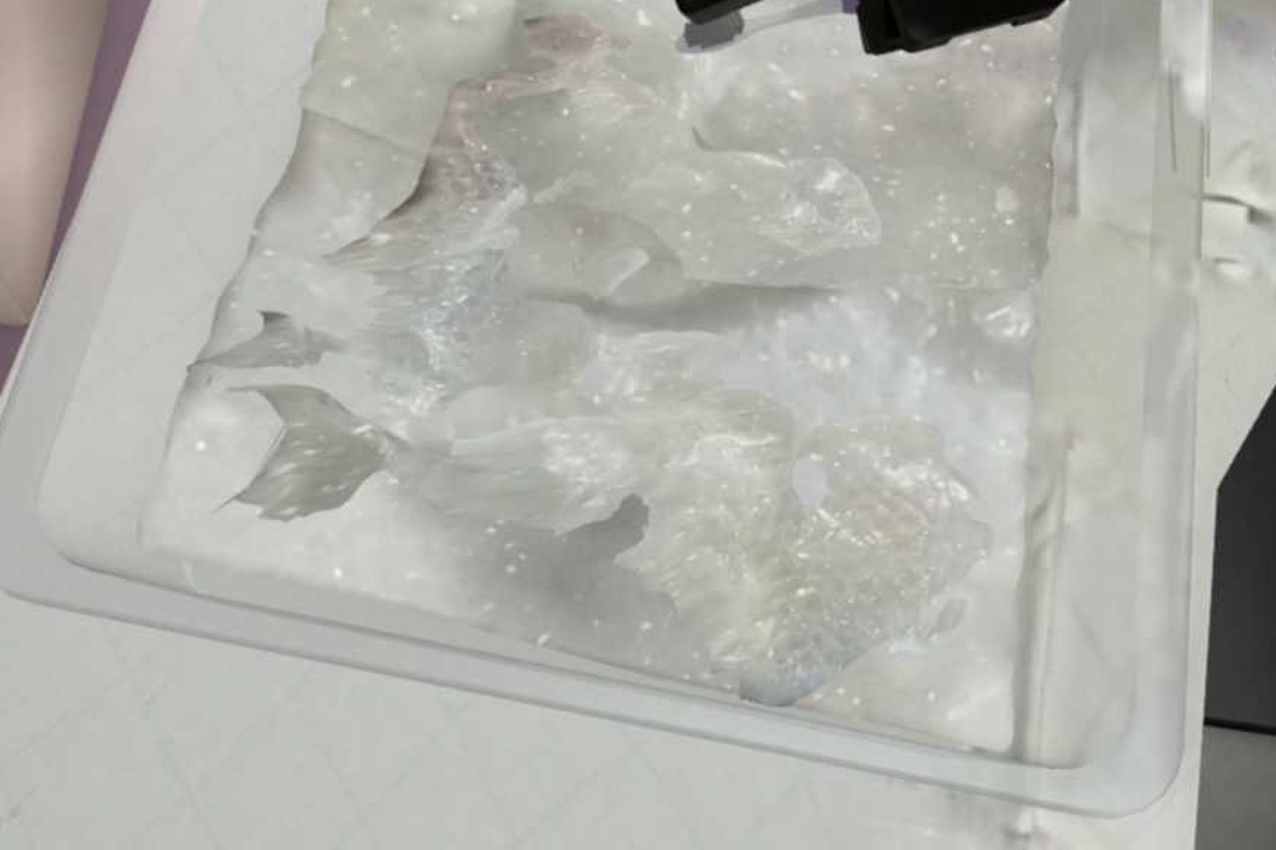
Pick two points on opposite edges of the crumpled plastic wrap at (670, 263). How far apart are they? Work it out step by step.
Physical span ≈ 30.2 cm
Endpoints: (285, 168), (1034, 353)
Apparent span = √((1034 − 285)² + (353 − 168)²) = 772 px
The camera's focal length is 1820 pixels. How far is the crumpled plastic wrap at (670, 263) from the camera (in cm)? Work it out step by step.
Depth = focal length × physical span / apparent span = 1820 × 30.2 / 772 = 71.2 cm
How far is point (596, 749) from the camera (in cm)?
66.7
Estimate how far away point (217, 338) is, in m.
0.654
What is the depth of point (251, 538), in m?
0.621
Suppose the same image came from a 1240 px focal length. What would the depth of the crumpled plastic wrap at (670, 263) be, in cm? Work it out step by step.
Depth = focal length × physical span / apparent span = 1240 × 30.2 / 772 = 48.5 cm
